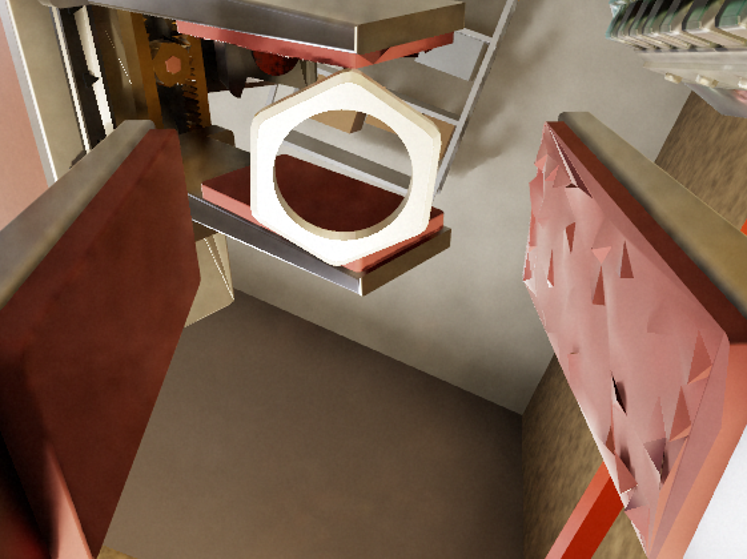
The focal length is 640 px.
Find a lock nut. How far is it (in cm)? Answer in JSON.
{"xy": [401, 115], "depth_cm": 8.4}
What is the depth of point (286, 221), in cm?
9.3
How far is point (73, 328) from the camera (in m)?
0.047
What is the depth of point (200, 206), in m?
0.124
